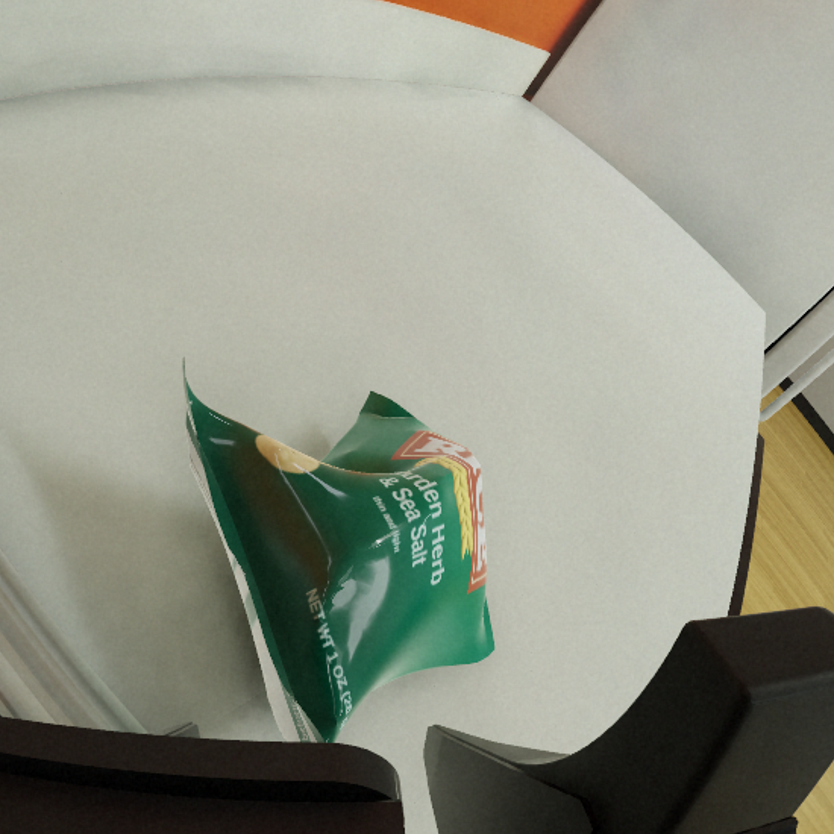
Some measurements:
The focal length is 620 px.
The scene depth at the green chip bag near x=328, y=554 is 0.164 metres.
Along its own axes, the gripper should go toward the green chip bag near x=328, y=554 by 0.005 metres right and 0.034 metres up.
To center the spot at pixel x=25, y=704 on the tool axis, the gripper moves 0.093 metres left and 0.016 metres down.
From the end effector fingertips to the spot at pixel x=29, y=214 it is 0.304 metres.
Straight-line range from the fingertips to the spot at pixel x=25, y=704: 0.097 metres.
